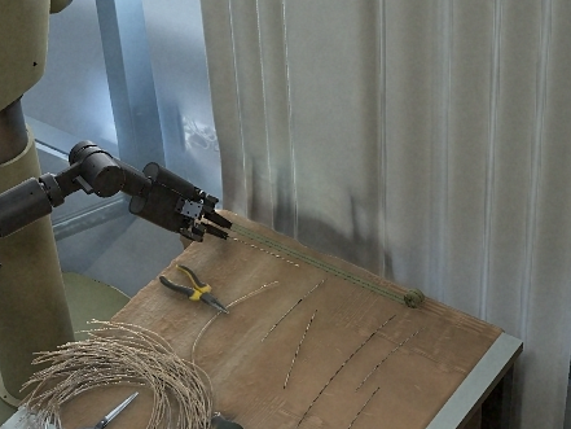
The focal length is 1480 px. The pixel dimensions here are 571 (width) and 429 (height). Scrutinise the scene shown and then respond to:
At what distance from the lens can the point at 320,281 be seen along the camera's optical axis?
263.6 centimetres

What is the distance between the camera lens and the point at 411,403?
2406mm

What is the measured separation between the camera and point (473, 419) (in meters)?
2.712

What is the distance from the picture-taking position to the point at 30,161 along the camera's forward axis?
2584 millimetres

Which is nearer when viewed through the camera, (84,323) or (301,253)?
(301,253)

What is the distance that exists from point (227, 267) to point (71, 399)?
397 mm

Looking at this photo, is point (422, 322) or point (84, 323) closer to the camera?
point (422, 322)

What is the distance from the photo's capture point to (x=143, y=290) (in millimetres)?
2642

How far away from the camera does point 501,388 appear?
2.535 meters

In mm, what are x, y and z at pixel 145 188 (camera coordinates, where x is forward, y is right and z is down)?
(2565, -243, -45)

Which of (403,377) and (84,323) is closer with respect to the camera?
(403,377)

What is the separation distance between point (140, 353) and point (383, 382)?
416 millimetres

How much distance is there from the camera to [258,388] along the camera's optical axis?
245.0 cm

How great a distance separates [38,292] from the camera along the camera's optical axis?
2.742m

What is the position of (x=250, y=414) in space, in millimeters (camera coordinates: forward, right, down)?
(2408, -57, 325)

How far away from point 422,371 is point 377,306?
0.564ft

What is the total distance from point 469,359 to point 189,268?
1.760ft

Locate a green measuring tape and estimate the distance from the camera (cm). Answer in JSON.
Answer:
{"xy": [414, 298], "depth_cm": 255.1}
